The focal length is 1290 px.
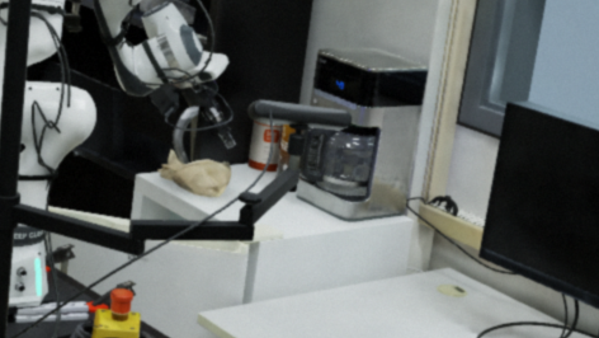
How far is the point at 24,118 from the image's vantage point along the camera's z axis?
7.260 ft

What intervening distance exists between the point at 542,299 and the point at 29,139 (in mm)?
1322

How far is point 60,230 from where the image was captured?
191.2 centimetres

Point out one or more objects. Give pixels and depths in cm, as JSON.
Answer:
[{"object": "coffee machine", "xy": [363, 80], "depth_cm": 287.6}, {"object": "crumpled brown paper", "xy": [197, 179], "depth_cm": 298.4}, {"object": "yellow emergency stop box", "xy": [128, 320], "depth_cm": 223.3}]

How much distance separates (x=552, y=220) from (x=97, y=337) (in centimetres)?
93.9

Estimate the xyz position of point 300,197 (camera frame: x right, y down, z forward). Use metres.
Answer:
(0.001, 0.068, 3.066)

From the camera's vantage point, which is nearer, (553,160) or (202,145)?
(553,160)

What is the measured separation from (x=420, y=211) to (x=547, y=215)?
62.6 centimetres

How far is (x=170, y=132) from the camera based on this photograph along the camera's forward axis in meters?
3.827

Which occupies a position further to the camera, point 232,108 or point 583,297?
point 232,108

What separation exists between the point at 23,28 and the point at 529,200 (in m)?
1.164

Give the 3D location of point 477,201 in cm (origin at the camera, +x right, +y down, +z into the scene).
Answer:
(42.8, 7.8, 311.3)

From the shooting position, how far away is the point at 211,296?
9.040 feet

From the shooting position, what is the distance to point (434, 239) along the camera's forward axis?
3230 mm

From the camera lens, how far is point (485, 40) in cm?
302.8

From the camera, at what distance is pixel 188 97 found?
9.114 feet

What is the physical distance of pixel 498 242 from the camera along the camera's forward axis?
2.668 meters

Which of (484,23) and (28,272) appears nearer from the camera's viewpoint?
(28,272)
